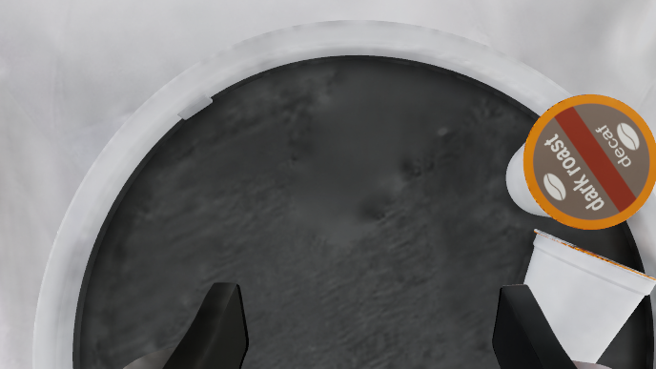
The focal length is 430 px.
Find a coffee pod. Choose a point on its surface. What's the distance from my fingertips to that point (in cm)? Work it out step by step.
Where the fingertips would meet: pixel (369, 300), depth ≈ 12.8 cm
Coffee pod: pixel (574, 176), depth ≈ 15.9 cm
Ahead = object depth - fingertip depth = 15.9 - 12.8 = 3.1 cm
Right of the fingertips ≈ 7.6 cm
Down from the fingertips ≈ -4.1 cm
Distance = sqrt(ahead^2 + right^2 + down^2) = sqrt(3.1^2 + 7.6^2 + (-4.1)^2) = 9.2 cm
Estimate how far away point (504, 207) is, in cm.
20.2
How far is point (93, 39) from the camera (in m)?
0.376
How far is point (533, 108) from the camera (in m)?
0.198
